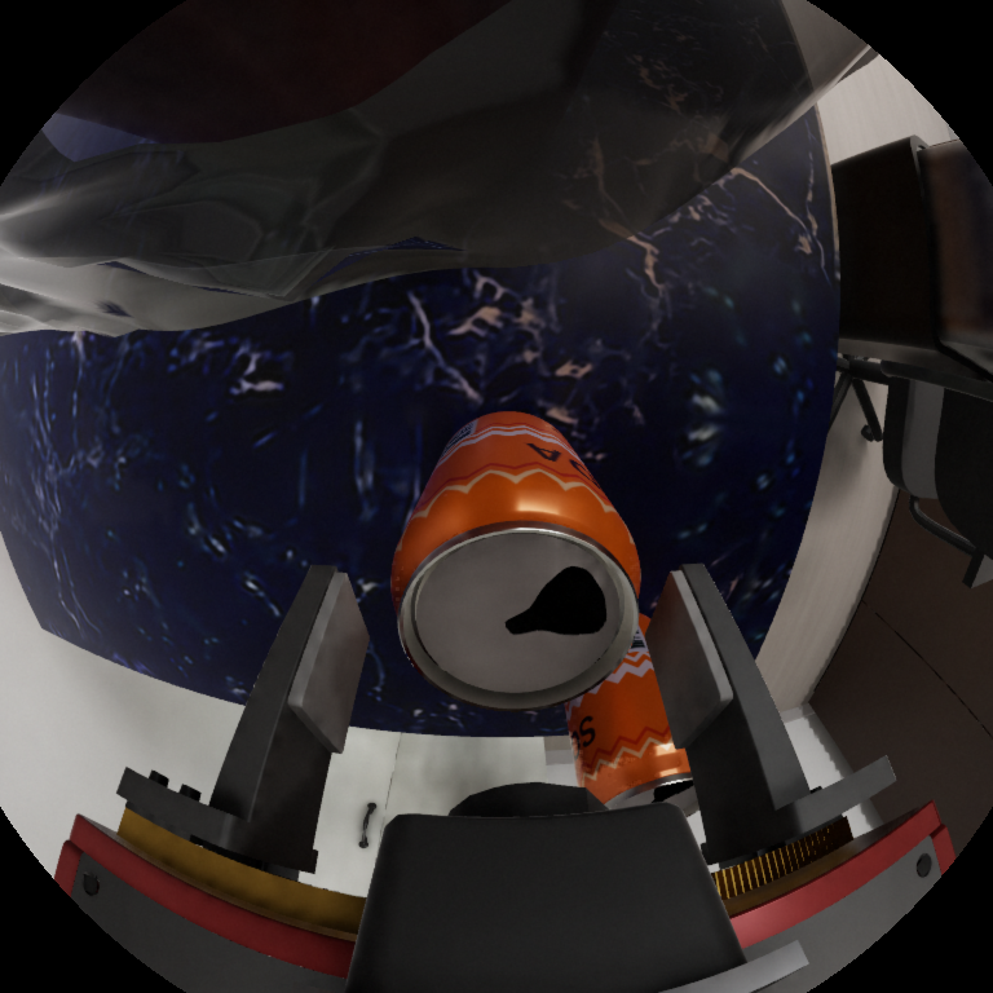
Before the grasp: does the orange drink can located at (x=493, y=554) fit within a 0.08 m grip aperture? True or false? True
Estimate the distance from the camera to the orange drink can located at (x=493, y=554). 0.084 m
